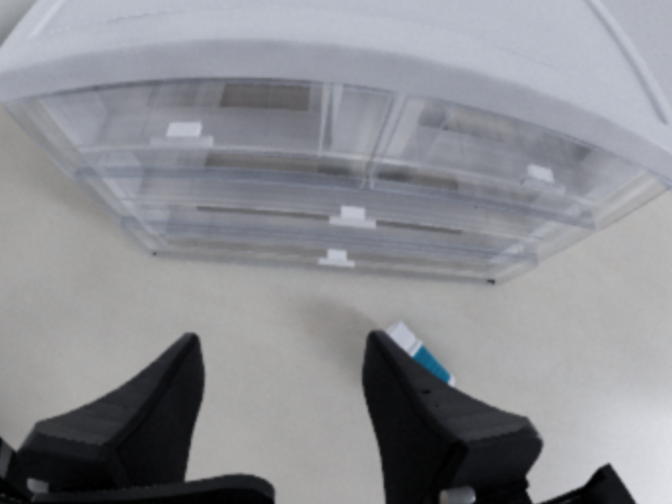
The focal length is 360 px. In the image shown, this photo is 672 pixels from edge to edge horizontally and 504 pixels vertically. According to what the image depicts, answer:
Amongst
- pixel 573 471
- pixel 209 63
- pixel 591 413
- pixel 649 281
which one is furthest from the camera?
pixel 649 281

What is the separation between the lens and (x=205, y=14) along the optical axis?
98 mm

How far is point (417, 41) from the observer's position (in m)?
0.10

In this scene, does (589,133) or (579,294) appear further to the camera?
(579,294)

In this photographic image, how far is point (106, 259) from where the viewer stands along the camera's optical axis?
293 millimetres

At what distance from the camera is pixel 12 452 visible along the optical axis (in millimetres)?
722

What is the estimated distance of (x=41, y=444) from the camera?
4.1 centimetres

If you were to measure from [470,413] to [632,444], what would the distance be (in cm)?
47.2

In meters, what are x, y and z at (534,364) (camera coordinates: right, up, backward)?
(0.207, -0.111, -0.317)

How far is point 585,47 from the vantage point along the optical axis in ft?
0.44

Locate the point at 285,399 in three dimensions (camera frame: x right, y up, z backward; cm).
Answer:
(-4.0, -12.3, -27.7)

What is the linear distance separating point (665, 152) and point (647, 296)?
15.53 inches

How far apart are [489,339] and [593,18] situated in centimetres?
28.5

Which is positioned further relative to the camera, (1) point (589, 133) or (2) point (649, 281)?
(2) point (649, 281)

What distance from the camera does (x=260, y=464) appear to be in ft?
0.84

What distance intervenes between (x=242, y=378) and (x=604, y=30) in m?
0.38

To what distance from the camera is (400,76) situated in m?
0.11
